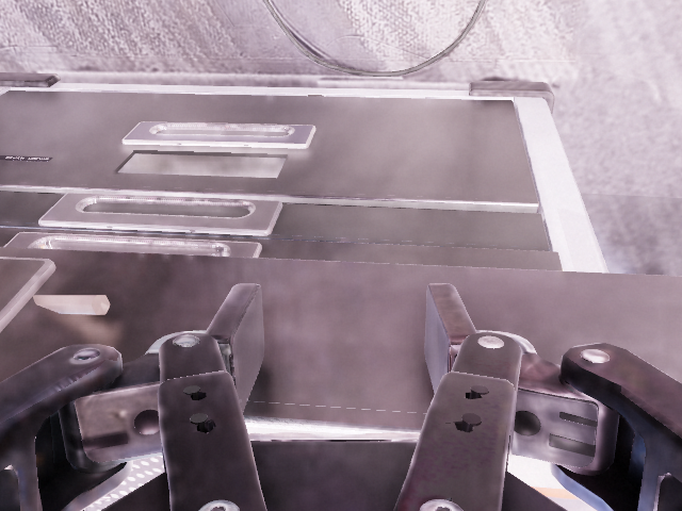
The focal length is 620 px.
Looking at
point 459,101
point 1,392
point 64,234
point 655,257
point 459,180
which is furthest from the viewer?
point 655,257

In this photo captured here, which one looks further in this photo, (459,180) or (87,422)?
(459,180)

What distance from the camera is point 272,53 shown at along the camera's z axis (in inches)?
36.73

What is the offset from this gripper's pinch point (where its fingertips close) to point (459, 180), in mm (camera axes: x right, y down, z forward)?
(108, -86, 396)

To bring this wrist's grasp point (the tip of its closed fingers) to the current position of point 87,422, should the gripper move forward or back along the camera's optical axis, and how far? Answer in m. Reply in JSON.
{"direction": "back", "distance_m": 0.056}

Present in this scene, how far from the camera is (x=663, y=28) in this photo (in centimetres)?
83.5

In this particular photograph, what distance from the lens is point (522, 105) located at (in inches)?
27.96

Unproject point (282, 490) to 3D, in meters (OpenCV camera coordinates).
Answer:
(-0.008, 0.032, 0.085)

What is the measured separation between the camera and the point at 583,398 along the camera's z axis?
114 mm

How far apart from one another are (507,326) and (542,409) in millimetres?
66

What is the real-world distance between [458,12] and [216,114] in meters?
0.38

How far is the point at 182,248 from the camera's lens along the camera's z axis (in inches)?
18.97

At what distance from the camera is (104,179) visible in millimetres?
595

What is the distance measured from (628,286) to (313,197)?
0.38 meters

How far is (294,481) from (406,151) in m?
0.56

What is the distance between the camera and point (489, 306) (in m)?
0.19

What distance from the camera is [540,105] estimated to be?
0.71 m

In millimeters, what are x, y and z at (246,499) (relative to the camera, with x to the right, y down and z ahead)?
(-11, 29, 74)

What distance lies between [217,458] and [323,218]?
44.3 cm

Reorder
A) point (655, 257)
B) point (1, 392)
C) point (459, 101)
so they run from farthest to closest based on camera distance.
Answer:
point (655, 257)
point (459, 101)
point (1, 392)

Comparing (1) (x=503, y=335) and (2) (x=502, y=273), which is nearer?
(1) (x=503, y=335)

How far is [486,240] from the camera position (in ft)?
1.59

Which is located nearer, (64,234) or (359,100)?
(64,234)

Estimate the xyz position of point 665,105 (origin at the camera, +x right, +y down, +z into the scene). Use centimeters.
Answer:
(47.1, -21.7, 89.3)

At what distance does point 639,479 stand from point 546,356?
59 mm

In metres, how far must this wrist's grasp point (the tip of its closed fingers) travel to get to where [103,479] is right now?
0.07

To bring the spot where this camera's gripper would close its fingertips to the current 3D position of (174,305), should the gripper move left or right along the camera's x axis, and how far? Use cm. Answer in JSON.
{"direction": "left", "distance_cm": 5.3}
